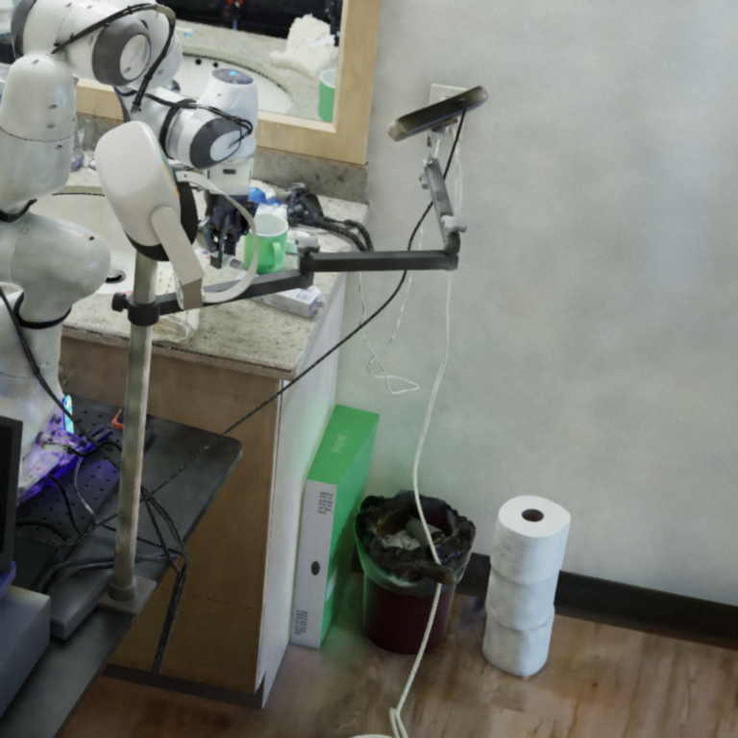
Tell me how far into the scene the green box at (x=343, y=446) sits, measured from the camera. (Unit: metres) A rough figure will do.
Roughly 4.7 m.
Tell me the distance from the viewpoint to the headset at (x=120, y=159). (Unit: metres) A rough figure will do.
Roughly 3.3 m.
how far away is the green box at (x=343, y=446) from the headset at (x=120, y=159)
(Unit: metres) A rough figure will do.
Roughly 1.5 m.
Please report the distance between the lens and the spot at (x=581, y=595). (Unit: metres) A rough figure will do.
Roughly 5.0 m.
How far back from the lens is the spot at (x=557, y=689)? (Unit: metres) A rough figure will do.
Roughly 4.8 m.
